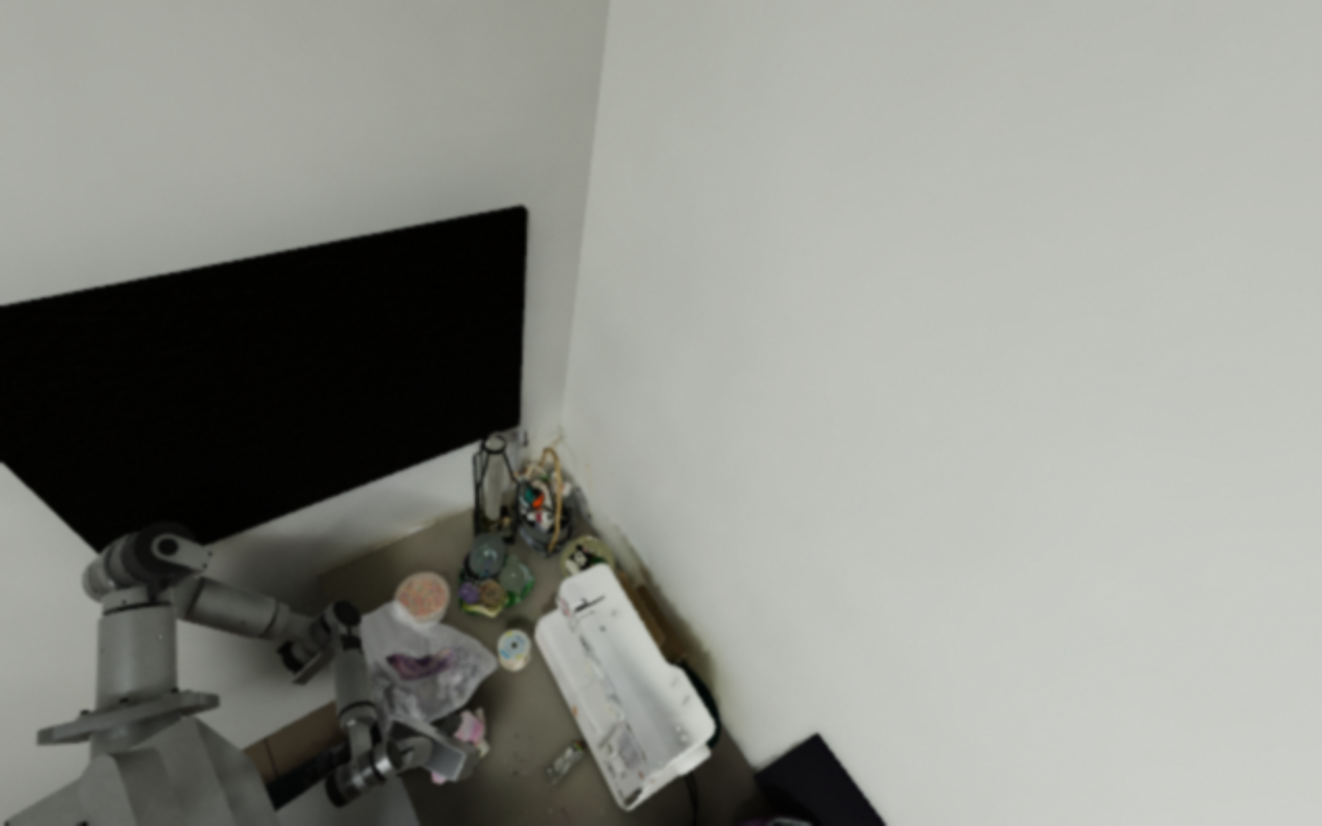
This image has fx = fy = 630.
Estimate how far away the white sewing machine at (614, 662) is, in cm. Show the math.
Physical span ≈ 40.2 cm
Edges: (570, 576), (674, 778)
Span in pixels = √((674 − 570)² + (778 − 576)²) = 227 px
Distance = focal length × physical span ÷ span in pixels = 630 × 40.2 ÷ 227 = 111.6 cm
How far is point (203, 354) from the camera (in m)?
0.84
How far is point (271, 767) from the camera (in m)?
1.75
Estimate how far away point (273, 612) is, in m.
1.02
